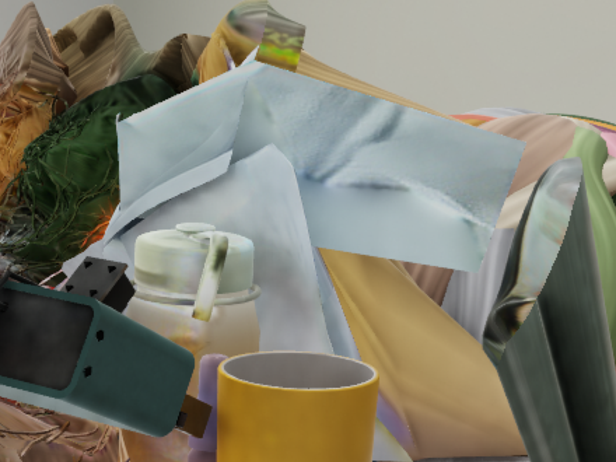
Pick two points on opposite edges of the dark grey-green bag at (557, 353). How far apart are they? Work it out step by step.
Real size ~ 6.5 cm
Edges: (493, 364), (611, 345)
Size in pixels = sqrt((611 - 493)**2 + (364 - 345)**2) = 120 px
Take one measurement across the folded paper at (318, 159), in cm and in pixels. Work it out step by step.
Real size ~ 23.9 cm
Edges: (117, 125), (508, 191)
Size in pixels = sqrt((508 - 117)**2 + (191 - 125)**2) = 397 px
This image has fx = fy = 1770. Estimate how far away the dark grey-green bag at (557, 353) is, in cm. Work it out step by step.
Distance = focal length * real size / size in pixels = 1770 * 6.5 / 120 = 95.9 cm
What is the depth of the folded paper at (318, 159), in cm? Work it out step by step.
Distance = focal length * real size / size in pixels = 1770 * 23.9 / 397 = 106.6 cm
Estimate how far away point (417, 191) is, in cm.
101.5
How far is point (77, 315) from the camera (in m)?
0.766
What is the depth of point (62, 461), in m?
0.991
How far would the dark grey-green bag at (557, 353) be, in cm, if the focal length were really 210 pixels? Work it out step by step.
Distance = focal length * real size / size in pixels = 210 * 6.5 / 120 = 11.4 cm
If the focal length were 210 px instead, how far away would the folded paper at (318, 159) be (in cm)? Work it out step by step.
Distance = focal length * real size / size in pixels = 210 * 23.9 / 397 = 12.6 cm
